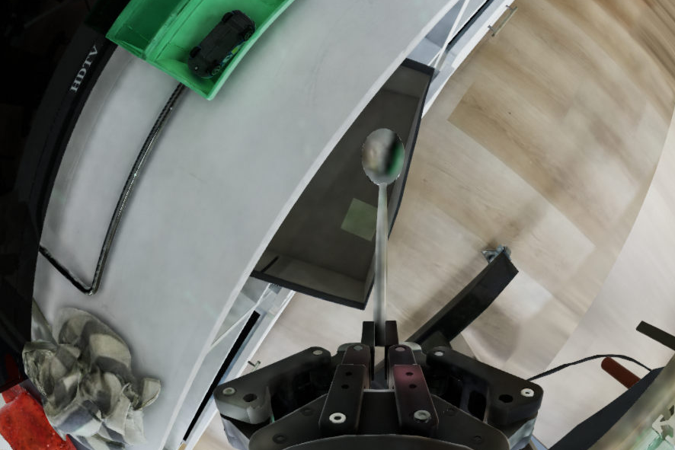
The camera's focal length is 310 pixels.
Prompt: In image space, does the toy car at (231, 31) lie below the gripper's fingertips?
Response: no

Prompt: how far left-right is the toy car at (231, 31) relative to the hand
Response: 12.6 cm to the left

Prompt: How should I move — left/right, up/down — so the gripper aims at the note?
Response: 2.8 cm to the left and 6.1 cm up

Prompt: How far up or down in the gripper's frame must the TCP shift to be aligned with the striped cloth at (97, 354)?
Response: 7.0 cm down

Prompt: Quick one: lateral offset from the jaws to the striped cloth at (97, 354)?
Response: 31.5 cm to the left

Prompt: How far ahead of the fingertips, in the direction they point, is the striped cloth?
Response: 3.2 cm

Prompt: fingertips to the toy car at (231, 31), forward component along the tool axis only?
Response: 4.4 cm

